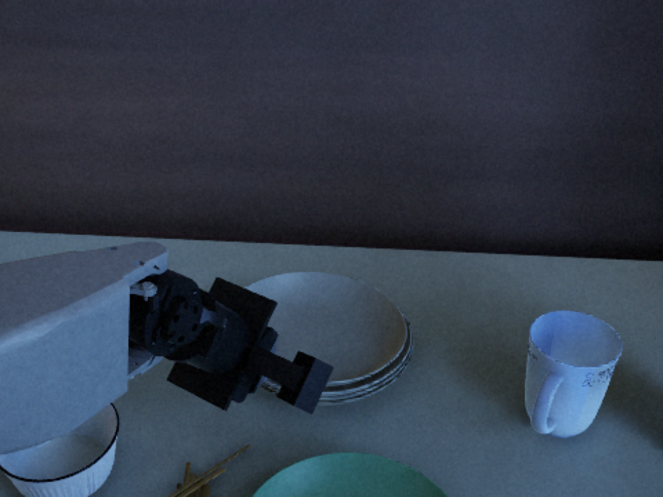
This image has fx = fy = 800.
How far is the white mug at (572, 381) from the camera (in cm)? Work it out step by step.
Real size: about 11.9 cm
Endpoints: (568, 437), (578, 312)
Size in the image = sqrt((578 - 568)^2 + (437 - 312)^2) = 125 px
Depth = focal length * real size / size in the image = 800 * 11.9 / 125 = 76.2 cm
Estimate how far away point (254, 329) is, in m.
0.688
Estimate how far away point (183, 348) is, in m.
0.634
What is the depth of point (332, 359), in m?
0.824
